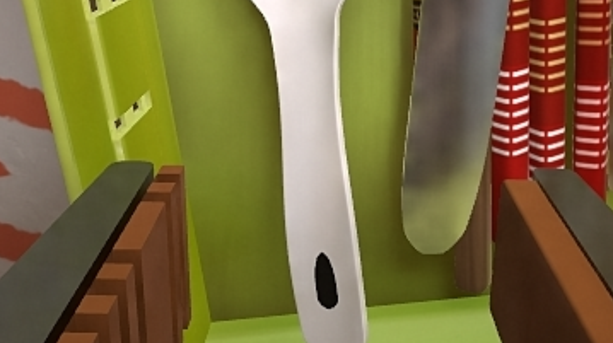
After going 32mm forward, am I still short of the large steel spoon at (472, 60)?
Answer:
yes
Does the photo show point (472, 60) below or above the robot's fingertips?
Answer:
Point (472, 60) appears above the robot's fingertips in the photo.
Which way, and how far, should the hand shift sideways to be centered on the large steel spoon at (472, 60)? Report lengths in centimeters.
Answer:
2.4cm right, more or less.
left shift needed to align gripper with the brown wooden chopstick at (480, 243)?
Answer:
no
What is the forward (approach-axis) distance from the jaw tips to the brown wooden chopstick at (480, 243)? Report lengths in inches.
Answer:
Roughly 2.8in.
